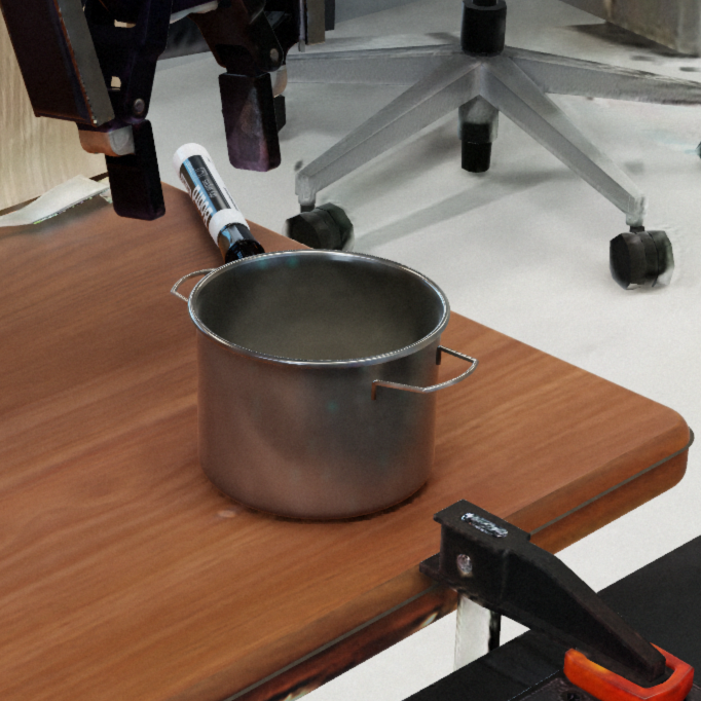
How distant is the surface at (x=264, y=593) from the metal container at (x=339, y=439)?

Approximately 6.4 cm.

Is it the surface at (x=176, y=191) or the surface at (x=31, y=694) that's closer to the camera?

The surface at (x=31, y=694).

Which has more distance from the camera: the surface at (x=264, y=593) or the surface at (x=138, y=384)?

The surface at (x=138, y=384).

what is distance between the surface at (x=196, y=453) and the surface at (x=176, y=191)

Approximately 25.3 cm.

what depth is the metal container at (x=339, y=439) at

Approximately 87.0 cm.

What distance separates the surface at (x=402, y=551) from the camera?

Approximately 87.2 cm.

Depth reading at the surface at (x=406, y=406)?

Approximately 87.8 cm.

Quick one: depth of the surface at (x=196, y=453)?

Approximately 93.2 cm.

